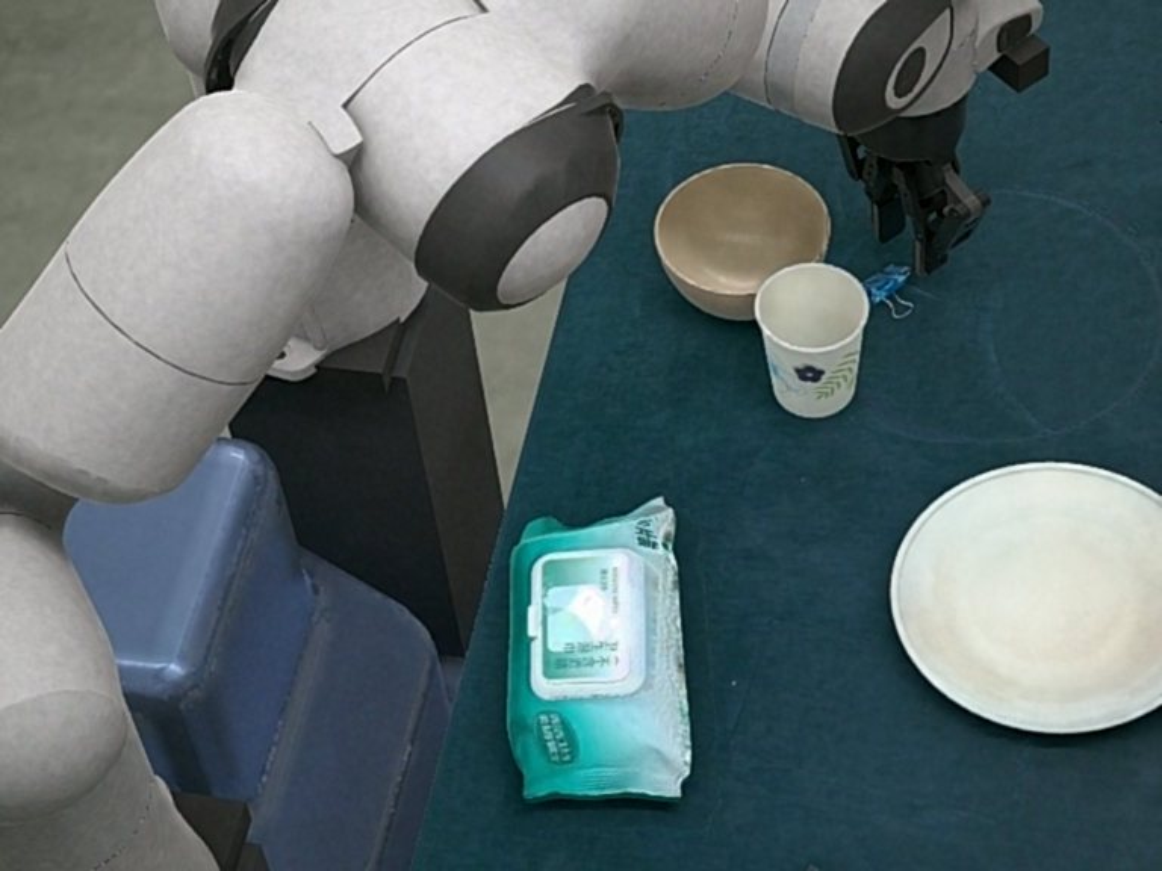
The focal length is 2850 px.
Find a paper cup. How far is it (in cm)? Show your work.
Pixel: (811, 354)
Endpoints: (811, 263), (811, 416)
Apparent span = 416 − 263 = 153 px
True span ≈ 10.0 cm
Distance = focal length × true span / apparent span = 2850 × 10.0 / 153 = 186.3 cm
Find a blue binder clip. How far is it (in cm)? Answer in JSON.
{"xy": [888, 275], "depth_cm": 190.9}
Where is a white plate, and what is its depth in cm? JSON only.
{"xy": [1028, 647], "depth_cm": 172.3}
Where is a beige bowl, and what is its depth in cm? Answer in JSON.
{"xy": [717, 242], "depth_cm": 193.5}
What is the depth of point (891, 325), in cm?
189.5
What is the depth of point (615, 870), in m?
1.660
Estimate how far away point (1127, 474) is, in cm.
180.4
